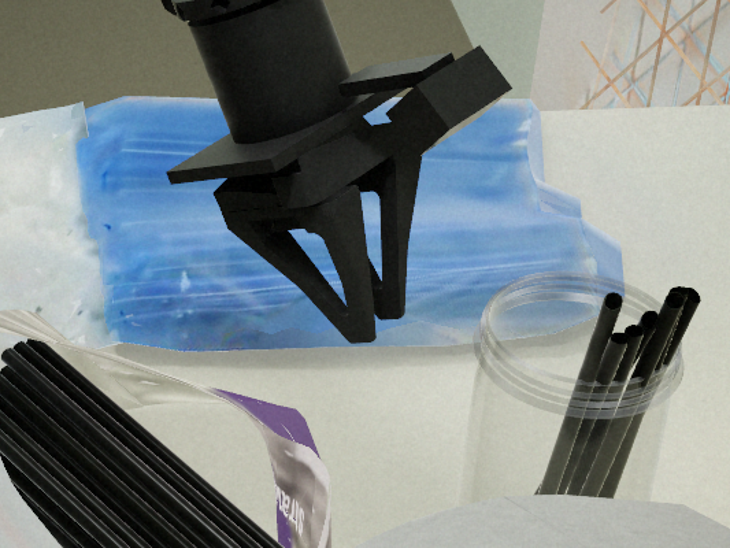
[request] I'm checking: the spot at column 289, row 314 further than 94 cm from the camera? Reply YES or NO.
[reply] YES.
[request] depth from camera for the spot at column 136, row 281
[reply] 149 cm.
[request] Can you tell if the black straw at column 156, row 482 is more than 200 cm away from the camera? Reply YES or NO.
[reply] NO.
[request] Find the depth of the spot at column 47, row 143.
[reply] 164 cm.
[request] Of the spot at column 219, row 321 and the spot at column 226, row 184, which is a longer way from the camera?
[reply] The spot at column 219, row 321.
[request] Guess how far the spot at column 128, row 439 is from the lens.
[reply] 131 cm.
